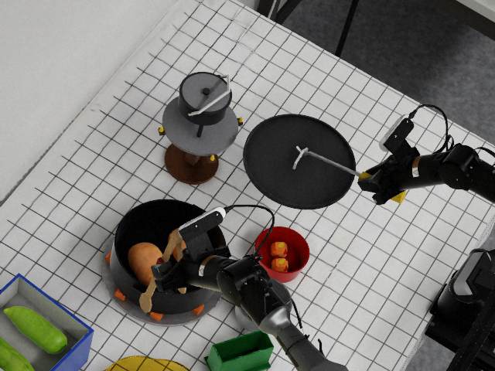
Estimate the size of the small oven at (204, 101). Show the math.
Physical size ≈ 10.7 cm
Opposite edges: (204, 72), (204, 125)
Size in the image = 125 - 72 = 53 px
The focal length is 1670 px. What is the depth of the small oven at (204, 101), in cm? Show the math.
Depth = focal length · physical size / size in the image = 1670 · 10.7 / 53 = 337.2 cm
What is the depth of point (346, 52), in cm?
460.7
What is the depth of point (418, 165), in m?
3.000
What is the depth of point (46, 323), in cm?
295.7
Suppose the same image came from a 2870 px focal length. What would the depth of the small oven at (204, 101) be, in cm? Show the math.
Depth = focal length · physical size / size in the image = 2870 · 10.7 / 53 = 579.4 cm
